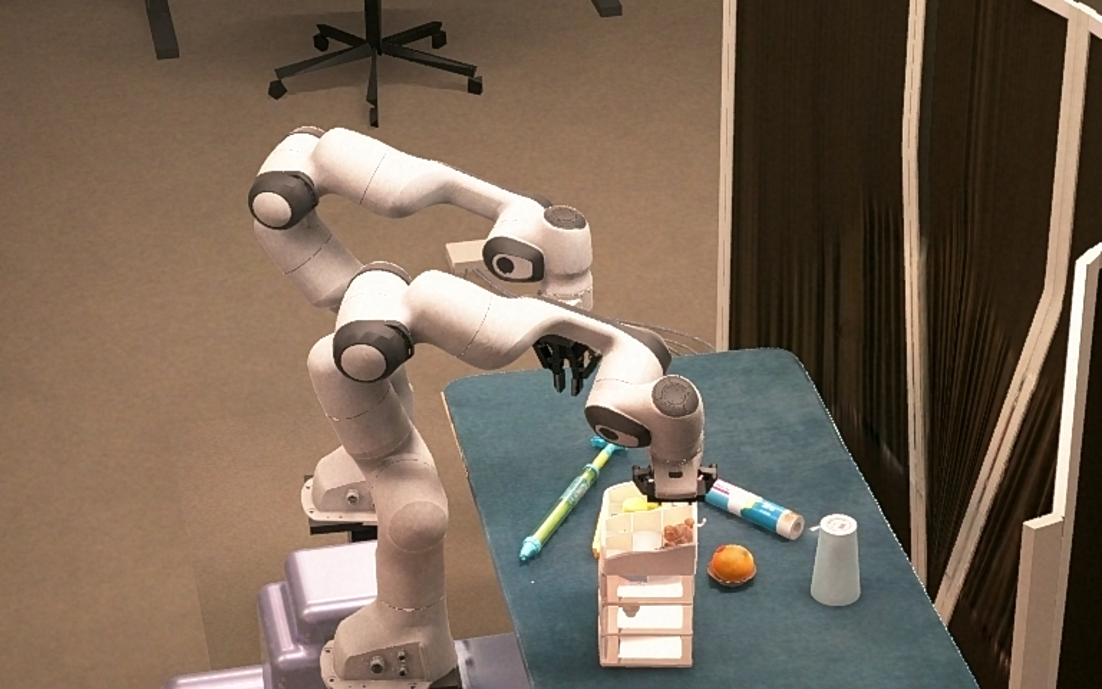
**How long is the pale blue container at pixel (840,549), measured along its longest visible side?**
0.15m.

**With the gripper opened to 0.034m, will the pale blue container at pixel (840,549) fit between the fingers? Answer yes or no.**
No.

